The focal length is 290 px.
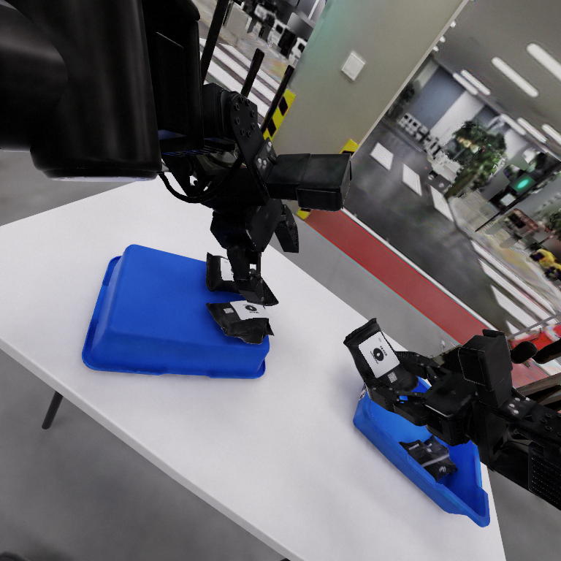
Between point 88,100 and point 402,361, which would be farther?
point 402,361

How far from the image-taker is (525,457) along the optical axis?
1.145 ft

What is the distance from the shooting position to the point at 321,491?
0.498 m

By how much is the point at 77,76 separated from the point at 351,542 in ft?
2.196

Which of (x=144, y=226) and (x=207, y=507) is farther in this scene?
(x=207, y=507)

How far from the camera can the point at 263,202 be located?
28.1cm

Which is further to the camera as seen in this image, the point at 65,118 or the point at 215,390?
the point at 215,390

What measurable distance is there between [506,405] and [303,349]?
417 millimetres

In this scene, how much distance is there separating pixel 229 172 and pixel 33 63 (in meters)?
0.155

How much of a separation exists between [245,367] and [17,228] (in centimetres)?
48.4

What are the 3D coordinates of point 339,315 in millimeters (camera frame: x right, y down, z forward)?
(173, 102, 838)

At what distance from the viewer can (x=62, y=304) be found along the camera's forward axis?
473 millimetres

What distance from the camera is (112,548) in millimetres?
852

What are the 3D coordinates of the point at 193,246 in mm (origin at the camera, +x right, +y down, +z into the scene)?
(-217, -84, 709)

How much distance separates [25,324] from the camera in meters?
0.430

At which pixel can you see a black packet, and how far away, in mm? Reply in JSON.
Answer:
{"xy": [382, 367], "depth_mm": 491}

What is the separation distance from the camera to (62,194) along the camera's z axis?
153.2cm

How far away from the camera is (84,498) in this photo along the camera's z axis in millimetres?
885
